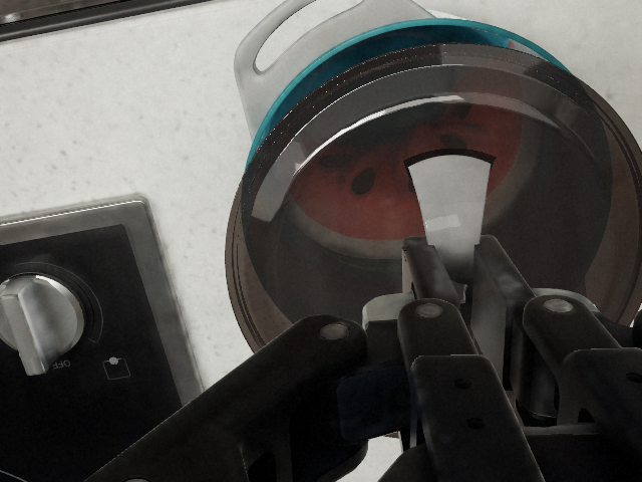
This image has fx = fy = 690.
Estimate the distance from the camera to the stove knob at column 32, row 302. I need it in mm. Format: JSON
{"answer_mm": 295}

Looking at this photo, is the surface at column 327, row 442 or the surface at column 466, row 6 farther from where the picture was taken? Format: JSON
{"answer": "surface at column 466, row 6"}

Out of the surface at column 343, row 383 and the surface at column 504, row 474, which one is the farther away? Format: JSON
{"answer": "surface at column 343, row 383"}

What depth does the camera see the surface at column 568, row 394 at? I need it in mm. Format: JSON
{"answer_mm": 108}

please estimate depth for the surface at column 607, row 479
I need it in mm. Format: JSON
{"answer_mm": 89}

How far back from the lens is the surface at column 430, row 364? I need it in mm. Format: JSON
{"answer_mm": 103}

